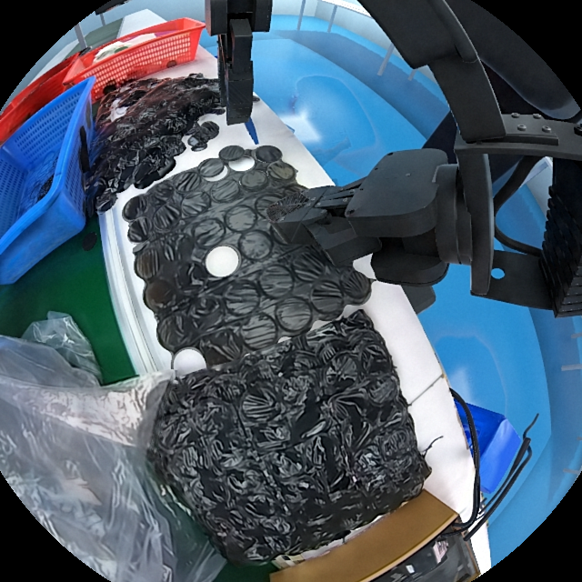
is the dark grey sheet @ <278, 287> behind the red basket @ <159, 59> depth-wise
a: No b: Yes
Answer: a
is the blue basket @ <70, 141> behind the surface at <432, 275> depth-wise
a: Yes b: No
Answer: a
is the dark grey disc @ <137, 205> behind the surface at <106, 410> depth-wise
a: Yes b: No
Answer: a
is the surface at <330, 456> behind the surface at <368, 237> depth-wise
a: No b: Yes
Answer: b
